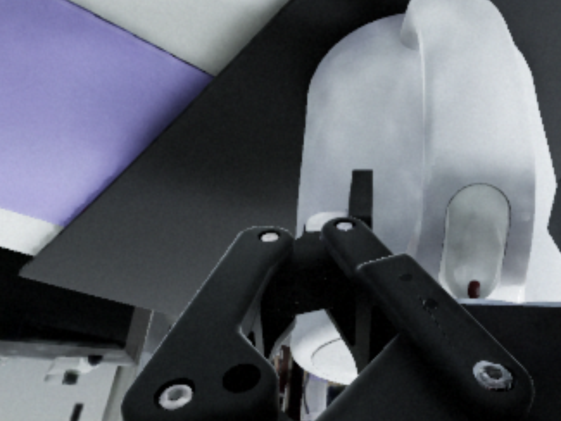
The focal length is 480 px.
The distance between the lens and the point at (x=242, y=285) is 10 cm.
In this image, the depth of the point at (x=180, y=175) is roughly 38 cm.
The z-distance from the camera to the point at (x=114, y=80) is 32 cm.
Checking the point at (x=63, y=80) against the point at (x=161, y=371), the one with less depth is the point at (x=161, y=371).
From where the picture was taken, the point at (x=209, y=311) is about 10 cm away.
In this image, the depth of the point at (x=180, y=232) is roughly 46 cm.
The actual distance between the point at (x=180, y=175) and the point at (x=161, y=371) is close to 30 cm.
